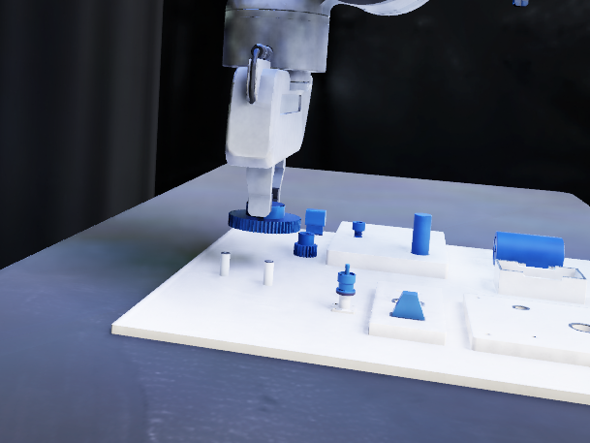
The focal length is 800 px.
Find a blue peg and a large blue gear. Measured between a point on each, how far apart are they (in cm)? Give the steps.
Blue peg: pixel (421, 241), depth: about 71.8 cm
Large blue gear: pixel (284, 224), depth: about 66.2 cm
Gap across the image: about 13.0 cm
Depth gap = 71.8 - 66.2 = 5.6 cm
Distance = sqrt(gap across the image^2 + depth gap^2) = sqrt(13.0^2 + 5.6^2) = 14.2 cm
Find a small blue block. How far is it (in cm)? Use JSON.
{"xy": [406, 310], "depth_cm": 54.3}
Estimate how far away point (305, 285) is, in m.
0.644
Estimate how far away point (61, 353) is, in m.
0.480
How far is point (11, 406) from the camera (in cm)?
40.3
